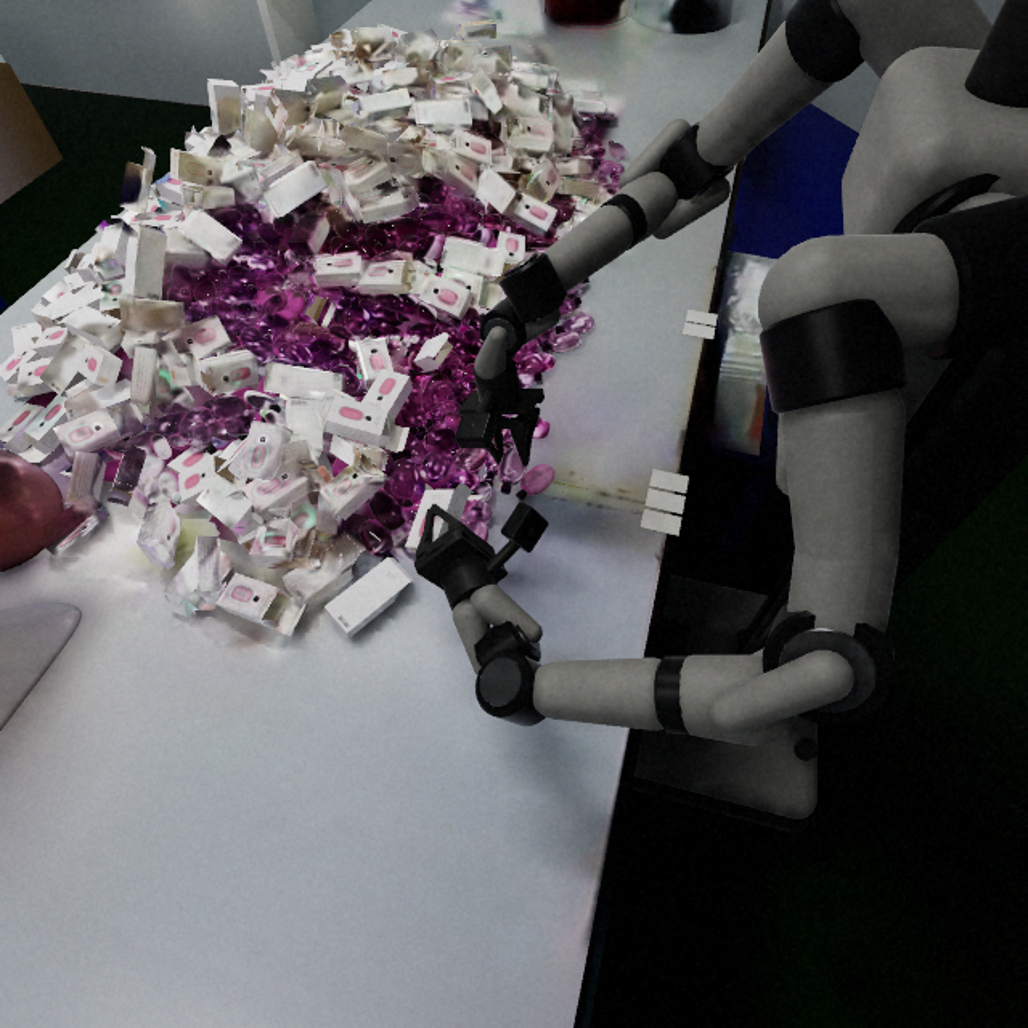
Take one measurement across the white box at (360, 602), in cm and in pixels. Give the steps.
Real span ~ 11.4 cm
Endpoints: (335, 623), (404, 568)
Span in the image = sqrt((404 - 335)**2 + (623 - 568)**2) = 88 px
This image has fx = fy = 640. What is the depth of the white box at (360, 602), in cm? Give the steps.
Depth = focal length * real span / span in the image = 640 * 11.4 / 88 = 82.9 cm
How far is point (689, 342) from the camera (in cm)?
118.2
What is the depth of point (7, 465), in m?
1.011
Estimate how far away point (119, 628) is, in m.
0.865
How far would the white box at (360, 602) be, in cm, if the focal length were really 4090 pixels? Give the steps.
Depth = focal length * real span / span in the image = 4090 * 11.4 / 88 = 529.8 cm
